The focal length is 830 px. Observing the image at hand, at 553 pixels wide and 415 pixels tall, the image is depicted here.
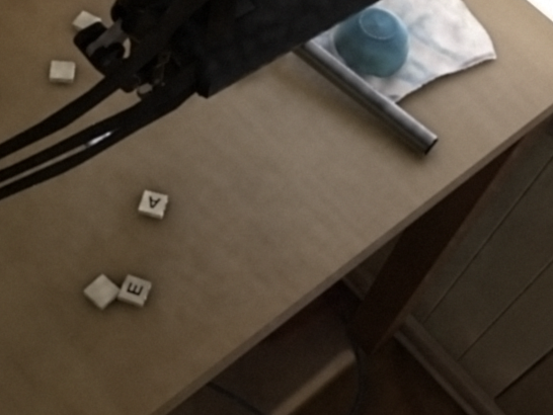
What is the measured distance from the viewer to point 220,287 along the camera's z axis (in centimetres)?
63.7

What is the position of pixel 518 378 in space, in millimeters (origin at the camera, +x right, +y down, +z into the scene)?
(377, 264, 1295)

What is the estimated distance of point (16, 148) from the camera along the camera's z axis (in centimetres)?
42.4

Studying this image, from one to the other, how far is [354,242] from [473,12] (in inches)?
12.36

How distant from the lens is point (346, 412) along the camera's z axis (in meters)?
1.386

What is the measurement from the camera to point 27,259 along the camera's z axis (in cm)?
62.3

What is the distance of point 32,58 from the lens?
0.717 m

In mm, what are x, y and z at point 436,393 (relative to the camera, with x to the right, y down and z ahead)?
(273, 316, 1428)

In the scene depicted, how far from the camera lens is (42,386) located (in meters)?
0.579

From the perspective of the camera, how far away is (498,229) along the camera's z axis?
113.4 cm

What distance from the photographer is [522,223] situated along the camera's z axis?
1091 millimetres

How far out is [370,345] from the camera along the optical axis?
55.68 inches

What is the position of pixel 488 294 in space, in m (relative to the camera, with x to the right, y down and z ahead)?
(0.316, 0.128, 1.231)

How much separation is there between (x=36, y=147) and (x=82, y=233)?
0.087m

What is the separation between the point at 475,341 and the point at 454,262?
0.518 ft
